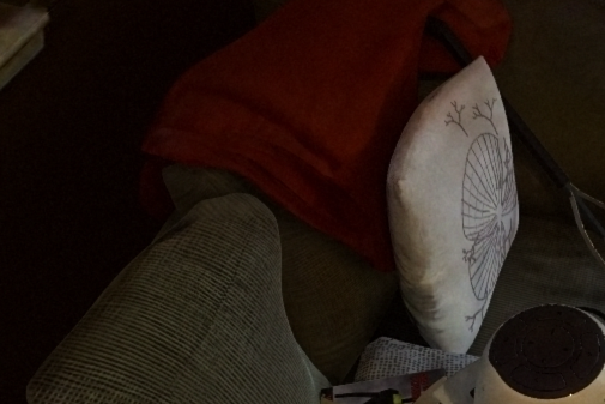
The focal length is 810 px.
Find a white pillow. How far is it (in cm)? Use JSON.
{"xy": [442, 150], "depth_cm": 108.4}
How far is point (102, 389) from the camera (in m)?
0.789
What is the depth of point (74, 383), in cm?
79.2
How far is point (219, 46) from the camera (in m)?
1.603
